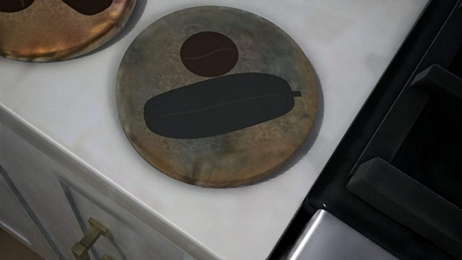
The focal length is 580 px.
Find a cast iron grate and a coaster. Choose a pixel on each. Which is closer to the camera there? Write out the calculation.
Cast iron grate: at (440, 223), depth: about 23.9 cm
Coaster: at (210, 74), depth: about 28.1 cm
Compare the depths: 23.9 < 28.1
Answer: cast iron grate
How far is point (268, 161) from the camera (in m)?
0.265
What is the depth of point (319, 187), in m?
0.269
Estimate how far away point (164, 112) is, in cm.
27.0
